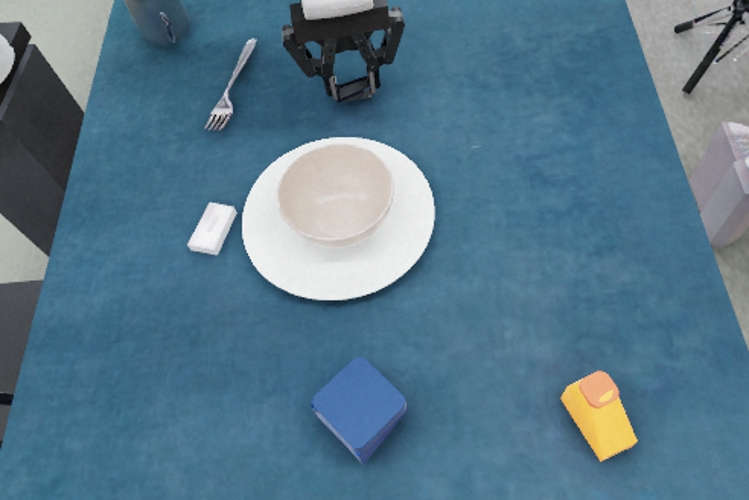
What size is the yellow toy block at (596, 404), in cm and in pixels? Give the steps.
True span: about 7.2 cm
Edge pixels: (581, 379), (623, 451)
Span in the image = sqrt((623 - 581)^2 + (451 - 379)^2) = 83 px
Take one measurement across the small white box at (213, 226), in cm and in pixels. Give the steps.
True span: about 5.8 cm
Edge pixels: (201, 251), (224, 205)
Span in the image = sqrt((224 - 201)^2 + (251 - 205)^2) = 51 px
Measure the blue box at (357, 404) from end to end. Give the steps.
True span: about 7.3 cm
Edge pixels: (331, 378), (387, 434)
Span in the image = sqrt((387 - 331)^2 + (434 - 378)^2) = 79 px
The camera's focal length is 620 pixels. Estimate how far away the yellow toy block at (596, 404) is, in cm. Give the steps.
Depth = focal length * true span / span in the image = 620 * 7.2 / 83 = 53.8 cm
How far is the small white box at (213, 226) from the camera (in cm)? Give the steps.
Depth = focal length * true span / span in the image = 620 * 5.8 / 51 = 70.5 cm
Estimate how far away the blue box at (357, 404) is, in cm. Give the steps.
Depth = focal length * true span / span in the image = 620 * 7.3 / 79 = 57.3 cm
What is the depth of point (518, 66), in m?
0.774
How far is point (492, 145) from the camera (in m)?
0.718
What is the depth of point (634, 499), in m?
0.525
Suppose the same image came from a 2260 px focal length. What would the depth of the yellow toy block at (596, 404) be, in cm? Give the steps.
Depth = focal length * true span / span in the image = 2260 * 7.2 / 83 = 196.0 cm
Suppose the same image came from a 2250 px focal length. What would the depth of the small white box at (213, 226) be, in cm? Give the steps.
Depth = focal length * true span / span in the image = 2250 * 5.8 / 51 = 255.9 cm
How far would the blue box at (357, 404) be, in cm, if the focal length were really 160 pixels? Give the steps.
Depth = focal length * true span / span in the image = 160 * 7.3 / 79 = 14.8 cm
